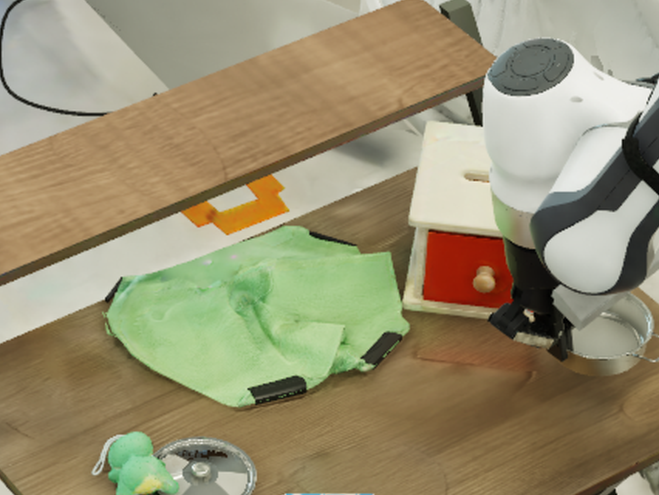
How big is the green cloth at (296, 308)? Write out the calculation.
True size ≈ 25.7 cm
Endpoints: (137, 359), (394, 278)
Apparent size = √((394 - 137)² + (359 - 278)²) = 269 px
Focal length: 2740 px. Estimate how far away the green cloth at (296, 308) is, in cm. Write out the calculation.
Distance = focal length · true size / apparent size = 2740 · 25.7 / 269 = 261.8 cm
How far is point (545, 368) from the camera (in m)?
2.521
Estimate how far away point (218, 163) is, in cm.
252.4
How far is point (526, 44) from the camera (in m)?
2.187
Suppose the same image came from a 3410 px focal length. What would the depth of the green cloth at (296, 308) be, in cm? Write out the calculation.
Distance = focal length · true size / apparent size = 3410 · 25.7 / 269 = 325.8 cm
